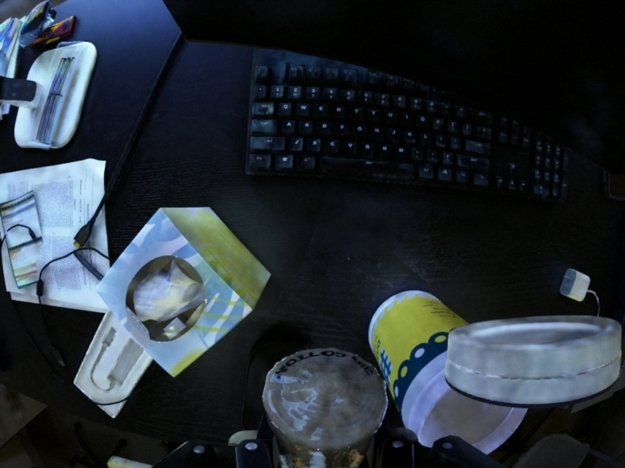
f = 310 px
How much distance lies between the white charger block seen at 575,291 and the striped card seen at 24,250, point to point?
A) 30.7 centimeters
B) 43.8 centimeters
C) 62.4 centimeters
D) 89.1 centimeters
D)

Checking: how far is the monitor cable seen at 88,227 from my camera right now?
A) 57.3 centimeters
B) 34.3 centimeters
C) 20.5 centimeters
B)

At what distance from the camera does the striped card seen at 24,250 appear?
A) 11.3 centimeters
B) 35.0 centimeters
C) 61.8 centimeters
D) 19.9 centimeters
B)

Looking at this photo, what's the depth of the white charger block seen at 575,291?
A) 22.6 centimeters
B) 51.6 centimeters
C) 34.1 centimeters
C)

Looking at this photo, what's the depth of the point at 130,355?
A) 19.1 centimeters
B) 37.2 centimeters
B)

Tell me if the point at 476,194 is nearer to the camera than 25 centimeters.
A) No
B) Yes
A)

Find the depth of the point at 170,362.
A) 15.6 centimeters
B) 24.0 centimeters
B)

So how far away from us is the point at 241,421 in this picture?
A) 15.4 centimeters
B) 9.8 centimeters
C) 38.5 centimeters
D) 24.4 centimeters
C)

